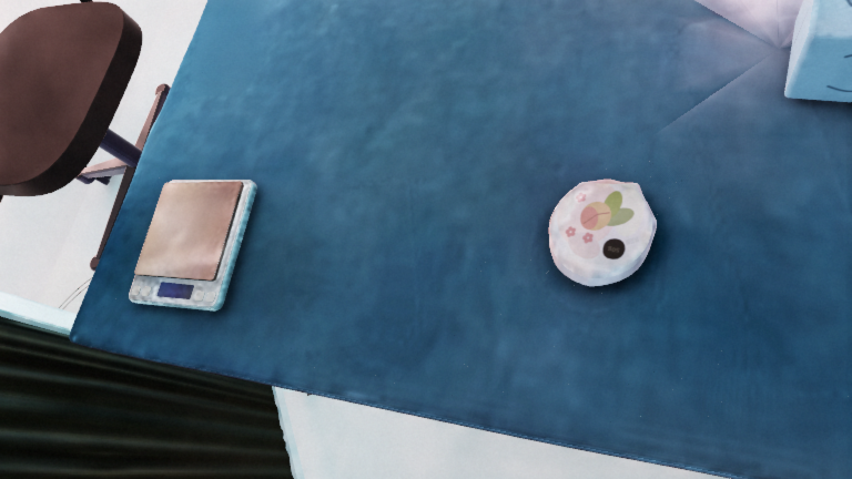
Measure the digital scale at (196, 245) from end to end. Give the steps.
Actual size ≈ 12.3 cm
Edges: (173, 306), (210, 179)
Apparent size = √((210 − 173)² + (306 − 179)²) = 132 px
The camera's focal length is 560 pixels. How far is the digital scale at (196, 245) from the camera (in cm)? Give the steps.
Distance from the camera = focal length × actual size ÷ apparent size = 560 × 12.3 ÷ 132 = 52.2 cm
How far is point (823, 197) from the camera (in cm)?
37.2
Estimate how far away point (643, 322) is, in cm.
37.9
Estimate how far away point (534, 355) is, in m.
0.394
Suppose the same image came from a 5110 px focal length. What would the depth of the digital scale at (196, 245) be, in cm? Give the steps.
Distance from the camera = focal length × actual size ÷ apparent size = 5110 × 12.3 ÷ 132 = 476.2 cm
